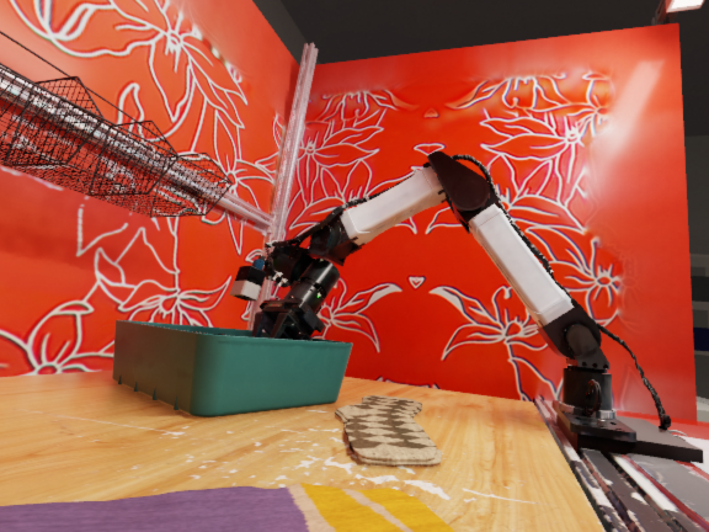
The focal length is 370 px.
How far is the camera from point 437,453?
12.83 inches

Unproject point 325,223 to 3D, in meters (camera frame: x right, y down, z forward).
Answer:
(-0.045, -0.071, 0.619)

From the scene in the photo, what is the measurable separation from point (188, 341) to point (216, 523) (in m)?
0.27

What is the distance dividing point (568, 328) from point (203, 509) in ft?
1.52

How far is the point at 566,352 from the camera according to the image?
476mm

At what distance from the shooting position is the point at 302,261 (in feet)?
2.23

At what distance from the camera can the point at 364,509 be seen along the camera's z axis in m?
0.21

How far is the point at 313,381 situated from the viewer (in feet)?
1.65

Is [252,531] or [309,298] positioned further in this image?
[309,298]

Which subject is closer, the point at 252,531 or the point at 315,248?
the point at 252,531

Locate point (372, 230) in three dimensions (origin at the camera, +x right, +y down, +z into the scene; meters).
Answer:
(0.034, -0.062, 0.642)

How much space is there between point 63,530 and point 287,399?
0.30 metres

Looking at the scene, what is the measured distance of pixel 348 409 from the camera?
0.48 m

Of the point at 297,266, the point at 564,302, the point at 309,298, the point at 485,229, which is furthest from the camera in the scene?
the point at 297,266

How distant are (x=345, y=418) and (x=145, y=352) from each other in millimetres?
270

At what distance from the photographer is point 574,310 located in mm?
482

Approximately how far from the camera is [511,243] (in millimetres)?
539
